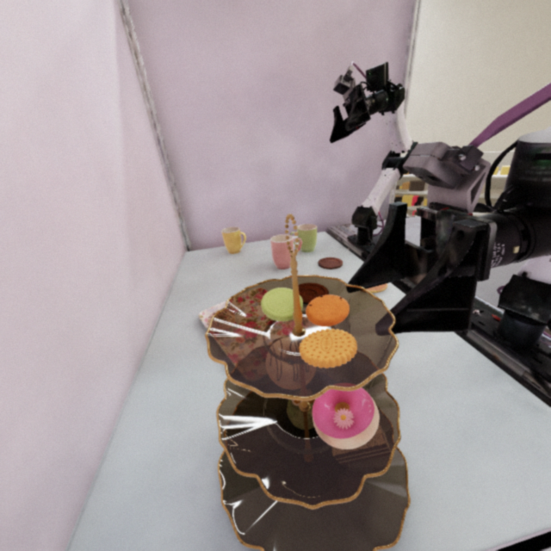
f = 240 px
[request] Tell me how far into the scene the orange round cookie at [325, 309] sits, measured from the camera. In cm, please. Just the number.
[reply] 25.2
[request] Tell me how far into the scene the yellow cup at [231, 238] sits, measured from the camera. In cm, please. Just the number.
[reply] 104.8
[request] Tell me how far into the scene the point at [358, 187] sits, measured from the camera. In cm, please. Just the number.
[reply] 124.3
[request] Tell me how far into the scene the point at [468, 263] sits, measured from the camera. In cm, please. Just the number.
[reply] 20.2
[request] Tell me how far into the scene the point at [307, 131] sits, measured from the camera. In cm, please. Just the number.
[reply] 108.3
